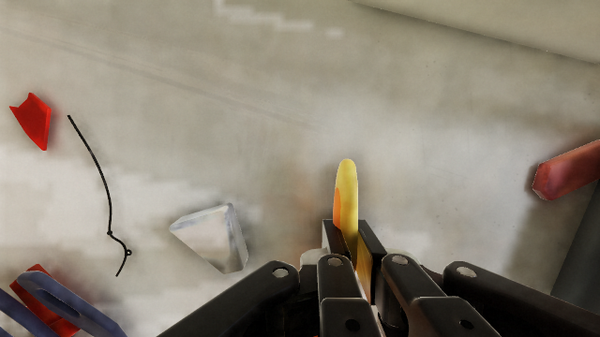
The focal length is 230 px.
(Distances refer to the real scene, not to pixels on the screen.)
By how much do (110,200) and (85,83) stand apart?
6.1 cm

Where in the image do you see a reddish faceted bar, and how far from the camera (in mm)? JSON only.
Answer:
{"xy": [561, 181], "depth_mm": 119}

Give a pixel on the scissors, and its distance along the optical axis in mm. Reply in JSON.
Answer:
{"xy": [41, 286], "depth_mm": 111}

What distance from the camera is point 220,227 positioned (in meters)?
0.114

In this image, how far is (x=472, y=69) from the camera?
0.117 metres

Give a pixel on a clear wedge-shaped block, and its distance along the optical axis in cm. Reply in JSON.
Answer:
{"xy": [205, 238], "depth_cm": 11.5}

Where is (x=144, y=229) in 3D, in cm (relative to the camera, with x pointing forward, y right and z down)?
(13.1, -8.7, 3.4)

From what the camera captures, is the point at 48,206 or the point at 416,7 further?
the point at 48,206

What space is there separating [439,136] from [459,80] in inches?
1.15

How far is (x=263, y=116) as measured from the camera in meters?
0.121

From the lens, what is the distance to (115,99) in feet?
0.392

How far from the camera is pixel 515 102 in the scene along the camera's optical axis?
4.71 inches

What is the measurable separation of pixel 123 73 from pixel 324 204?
0.404 feet

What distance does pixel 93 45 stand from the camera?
0.115 meters

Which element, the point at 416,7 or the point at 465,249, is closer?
the point at 416,7

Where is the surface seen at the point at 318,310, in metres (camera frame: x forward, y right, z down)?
(0.073, 0.006, 0.044)

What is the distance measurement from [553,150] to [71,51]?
252 millimetres

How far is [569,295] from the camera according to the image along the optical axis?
0.417 ft

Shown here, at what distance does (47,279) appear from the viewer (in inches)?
4.43
